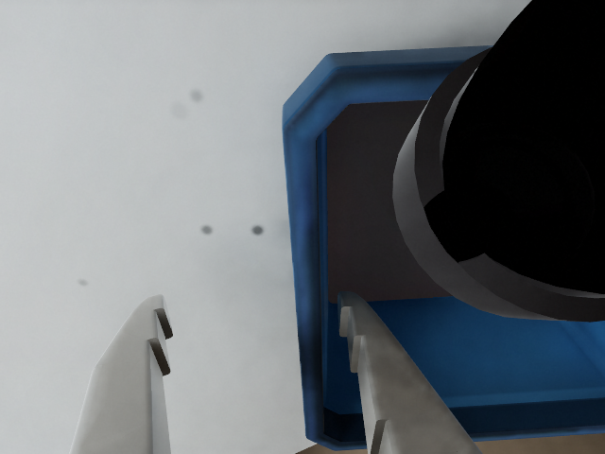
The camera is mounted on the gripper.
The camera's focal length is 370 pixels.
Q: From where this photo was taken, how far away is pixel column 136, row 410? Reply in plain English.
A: Approximately 6.9 cm.
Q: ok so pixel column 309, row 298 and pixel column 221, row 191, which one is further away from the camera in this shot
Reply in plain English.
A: That would be pixel column 221, row 191.
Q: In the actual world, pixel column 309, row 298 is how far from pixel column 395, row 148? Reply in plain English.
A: ~6.1 cm
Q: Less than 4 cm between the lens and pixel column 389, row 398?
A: no
